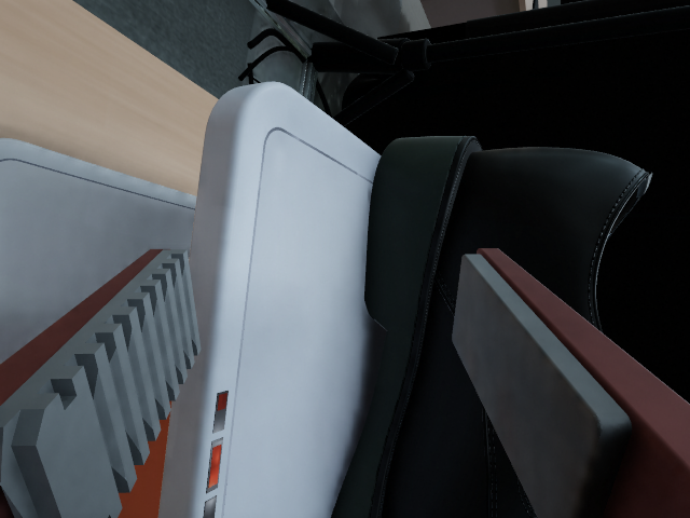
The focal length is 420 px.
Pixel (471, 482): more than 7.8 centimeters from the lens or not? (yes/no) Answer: yes
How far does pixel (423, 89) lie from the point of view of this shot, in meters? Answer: Looks like 1.717 meters.
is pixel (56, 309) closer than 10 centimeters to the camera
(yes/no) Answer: no
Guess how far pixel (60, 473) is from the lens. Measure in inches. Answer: Its depth is about 1.5 inches.
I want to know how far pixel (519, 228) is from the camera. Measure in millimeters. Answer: Maybe 144 millimeters.
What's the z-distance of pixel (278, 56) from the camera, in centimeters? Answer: Somewhere near 150.2 centimeters.
